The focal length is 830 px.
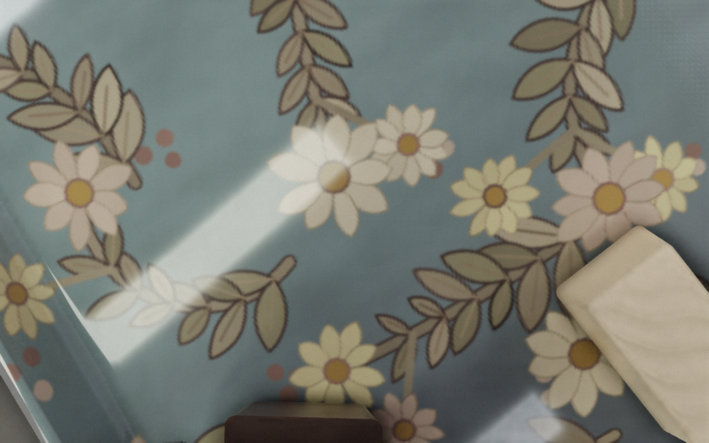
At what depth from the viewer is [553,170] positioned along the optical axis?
154mm

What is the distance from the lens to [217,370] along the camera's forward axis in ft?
0.519

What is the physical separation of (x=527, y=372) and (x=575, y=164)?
0.132 feet

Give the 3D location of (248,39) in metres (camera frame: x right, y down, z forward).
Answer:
(-0.019, -0.033, 0.151)

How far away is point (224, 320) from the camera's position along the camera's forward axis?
15.7cm

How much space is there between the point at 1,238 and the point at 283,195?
0.052 metres

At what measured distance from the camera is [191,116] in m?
0.153

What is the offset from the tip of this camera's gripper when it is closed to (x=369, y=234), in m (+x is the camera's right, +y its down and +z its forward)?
(0.009, -0.035, 0.015)

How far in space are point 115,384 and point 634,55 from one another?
0.115 meters

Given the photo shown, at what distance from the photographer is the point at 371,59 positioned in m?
0.152

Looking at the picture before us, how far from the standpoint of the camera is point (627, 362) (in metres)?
0.144

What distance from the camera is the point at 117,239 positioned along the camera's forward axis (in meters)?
0.156

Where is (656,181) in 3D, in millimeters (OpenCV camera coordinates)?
(56, -7, 154)

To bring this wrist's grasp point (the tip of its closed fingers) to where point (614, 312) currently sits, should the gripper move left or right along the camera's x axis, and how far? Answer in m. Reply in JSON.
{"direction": "right", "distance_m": 0.050}

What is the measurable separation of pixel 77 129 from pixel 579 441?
0.366 ft

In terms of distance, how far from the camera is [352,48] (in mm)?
152

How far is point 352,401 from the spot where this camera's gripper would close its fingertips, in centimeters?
2.0

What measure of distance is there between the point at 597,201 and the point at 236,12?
7.5 cm

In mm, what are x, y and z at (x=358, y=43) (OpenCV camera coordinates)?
(1, -32, 151)

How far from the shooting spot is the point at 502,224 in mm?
155
